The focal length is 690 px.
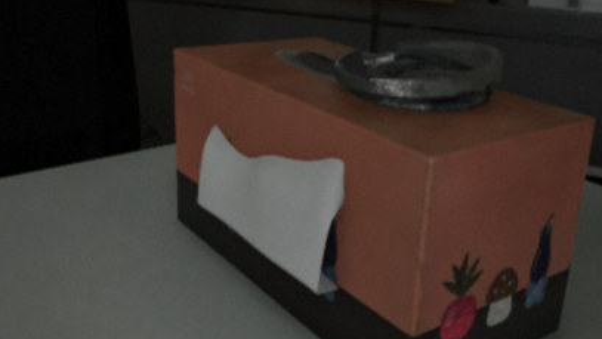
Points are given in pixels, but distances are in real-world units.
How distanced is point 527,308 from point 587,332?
5.4 centimetres

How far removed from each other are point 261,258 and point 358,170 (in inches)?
4.46

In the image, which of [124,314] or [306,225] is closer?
[306,225]

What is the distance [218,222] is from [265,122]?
3.78 inches

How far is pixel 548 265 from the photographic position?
346 mm

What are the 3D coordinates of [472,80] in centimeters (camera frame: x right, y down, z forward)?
(8.1, -4.2, 31.8)

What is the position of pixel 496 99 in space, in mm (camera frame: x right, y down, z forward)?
(102, -36, 352)

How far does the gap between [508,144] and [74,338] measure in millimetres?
235

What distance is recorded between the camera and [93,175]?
0.565m

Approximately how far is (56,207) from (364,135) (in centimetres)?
29.0

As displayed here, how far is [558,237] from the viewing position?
34.4 cm

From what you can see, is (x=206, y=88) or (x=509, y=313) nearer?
(x=509, y=313)

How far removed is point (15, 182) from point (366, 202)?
0.344 metres

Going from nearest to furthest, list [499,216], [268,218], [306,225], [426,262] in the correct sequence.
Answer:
[426,262] → [499,216] → [306,225] → [268,218]

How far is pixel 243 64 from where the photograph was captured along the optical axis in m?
0.407

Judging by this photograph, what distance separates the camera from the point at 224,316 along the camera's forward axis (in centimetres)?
38.1

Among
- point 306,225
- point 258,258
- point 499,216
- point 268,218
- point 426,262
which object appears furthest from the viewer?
point 258,258

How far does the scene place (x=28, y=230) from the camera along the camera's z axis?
18.54 inches

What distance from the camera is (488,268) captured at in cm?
31.5

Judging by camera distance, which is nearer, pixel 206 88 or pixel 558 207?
pixel 558 207

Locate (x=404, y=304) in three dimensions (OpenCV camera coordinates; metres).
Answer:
(0.045, 0.058, 0.298)

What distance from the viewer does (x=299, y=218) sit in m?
0.337

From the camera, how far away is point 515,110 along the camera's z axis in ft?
1.099
